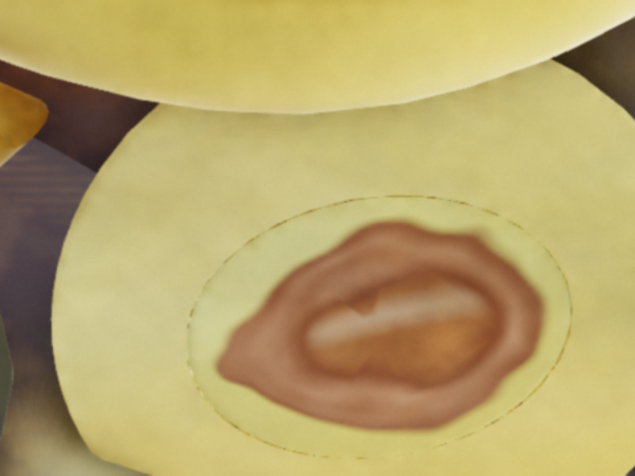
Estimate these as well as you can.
The direct distance between the surface at column 274, row 472 and the surface at column 201, row 389 works out to 1.3 cm.
The surface at column 85, row 442 lies at roughly 9.5 cm from the camera.
The distance from the surface at column 595, row 195 to the surface at column 568, row 172 is 0.4 cm.
The estimated depth of the surface at column 201, row 389 from the camera is 9.5 cm.
The straight-line distance between the surface at column 294, row 119 and the surface at column 98, row 239 is 2.2 cm.
The camera sees the surface at column 98, row 239 at a depth of 8.8 cm.
The estimated depth of the surface at column 595, row 195 from the camera is 8.7 cm.
